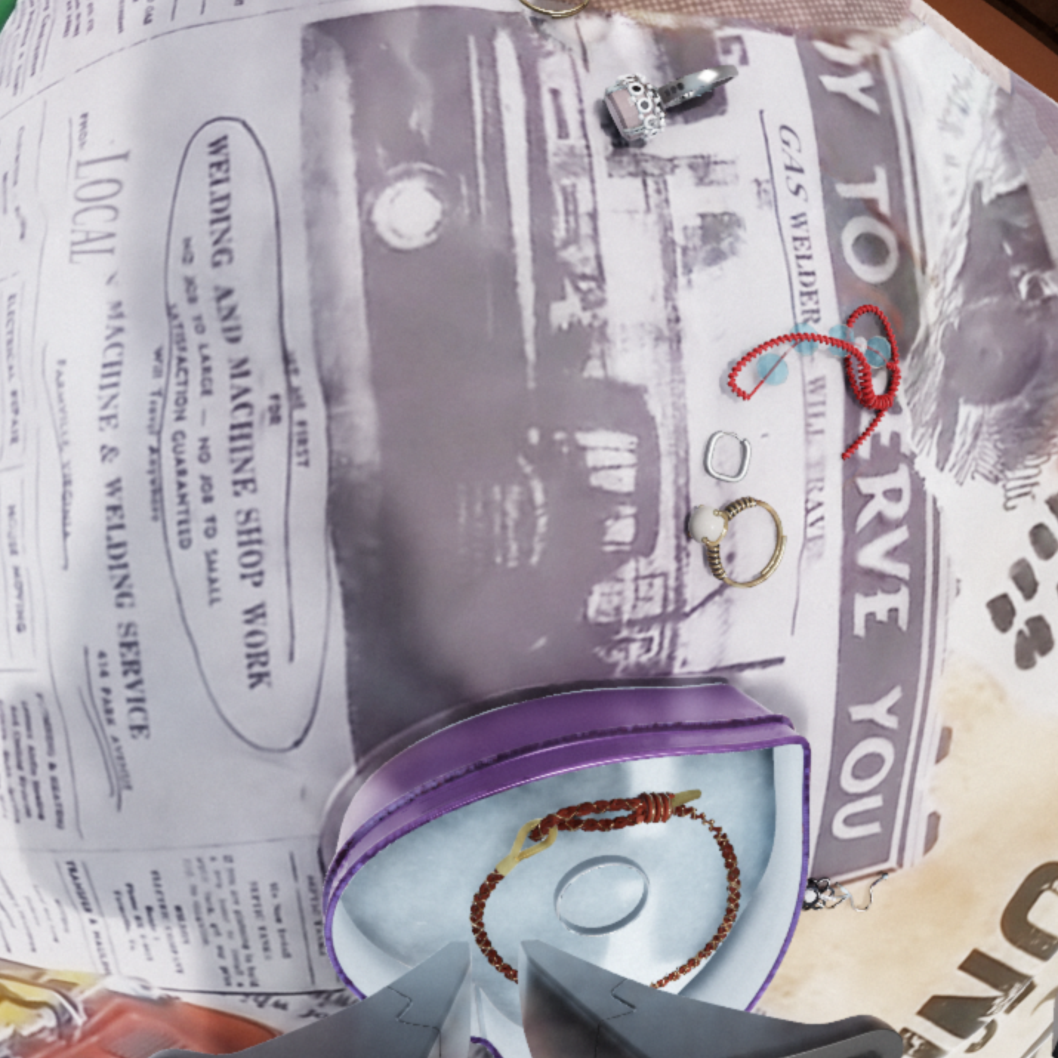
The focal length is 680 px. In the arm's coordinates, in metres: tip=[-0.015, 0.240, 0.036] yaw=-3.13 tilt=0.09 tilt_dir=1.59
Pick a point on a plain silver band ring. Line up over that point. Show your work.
Plain silver band ring: at (647, 888)
Going straight down, the gripper lands at: (490, 911)
Offset right in the image ≈ 0.034 m
Offset up in the image ≈ 0.006 m
Image right, in the arm's axes = (cos(yaw), sin(yaw)) = (cos(-3.13), sin(-3.13)) = (-1.000, -0.012)
Image up, in the arm's axes = (-sin(yaw), cos(yaw)) = (0.012, -1.000)
Move = offset right * image right + offset up * image up = 0.034 * (-1.000, -0.012) + 0.006 * (0.012, -1.000) = (-0.034, -0.006) m
Goal = tip + move = (-0.015, 0.240) + (-0.034, -0.006) = (-0.049, 0.234) m
Length of the move = sqrt((-0.034)^2 + (-0.006)^2) = 0.035 m
Already lined up (within 0.02 m)? 0.035 >= 0.02, so no
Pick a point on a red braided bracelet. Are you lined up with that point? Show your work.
Red braided bracelet: at (656, 804)
Going straight down, the gripper lands at: (490, 911)
Offset right in the image ≈ 0.033 m
Offset up in the image ≈ 0.028 m
Image right, in the arm's axes = (cos(yaw), sin(yaw)) = (cos(-3.13), sin(-3.13)) = (-1.000, -0.012)
Image up, in the arm's axes = (-sin(yaw), cos(yaw)) = (0.012, -1.000)
Move = offset right * image right + offset up * image up = 0.033 * (-1.000, -0.012) + 0.028 * (0.012, -1.000) = (-0.033, -0.028) m
Goal = tip + move = (-0.015, 0.240) + (-0.033, -0.028) = (-0.048, 0.212) m
Length of the move = sqrt((-0.033)^2 + (-0.028)^2) = 0.043 m
Lined up (within 0.02 m)? 0.043 >= 0.02, so no
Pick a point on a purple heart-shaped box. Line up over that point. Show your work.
Purple heart-shaped box: at (685, 713)
Going straight down, the gripper lands at: (490, 911)
Offset right in the image ≈ 0.040 m
Offset up in the image ≈ 0.046 m
Image right, in the arm's axes = (cos(yaw), sin(yaw)) = (cos(-3.13), sin(-3.13)) = (-1.000, -0.012)
Image up, in the arm's axes = (-sin(yaw), cos(yaw)) = (0.012, -1.000)
Move = offset right * image right + offset up * image up = 0.040 * (-1.000, -0.012) + 0.046 * (0.012, -1.000) = (-0.039, -0.046) m
Goal = tip + move = (-0.015, 0.240) + (-0.039, -0.046) = (-0.054, 0.194) m
Length of the move = sqrt((-0.039)^2 + (-0.046)^2) = 0.060 m
Already lined up (within 0.02 m)? 0.060 >= 0.02, so no
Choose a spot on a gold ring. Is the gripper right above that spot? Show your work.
Gold ring: at (712, 529)
Going straight down, the gripper lands at: (490, 911)
Offset right in the image ≈ 0.045 m
Offset up in the image ≈ 0.083 m
Image right, in the arm's axes = (cos(yaw), sin(yaw)) = (cos(-3.13), sin(-3.13)) = (-1.000, -0.012)
Image up, in the arm's axes = (-sin(yaw), cos(yaw)) = (0.012, -1.000)
Move = offset right * image right + offset up * image up = 0.045 * (-1.000, -0.012) + 0.083 * (0.012, -1.000) = (-0.044, -0.084) m
Goal = tip + move = (-0.015, 0.240) + (-0.044, -0.084) = (-0.059, 0.156) m
Length of the move = sqrt((-0.044)^2 + (-0.084)^2) = 0.095 m
Lined up (within 0.02 m)? 0.095 >= 0.02, so no
